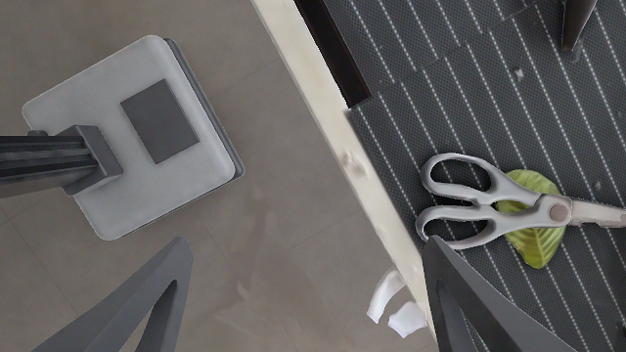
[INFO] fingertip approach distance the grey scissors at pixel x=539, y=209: 9.8 centimetres
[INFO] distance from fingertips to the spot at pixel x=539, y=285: 26.7 centimetres
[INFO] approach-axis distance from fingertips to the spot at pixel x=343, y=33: 18.9 centimetres
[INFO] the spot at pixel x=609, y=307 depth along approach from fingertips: 6.2 centimetres
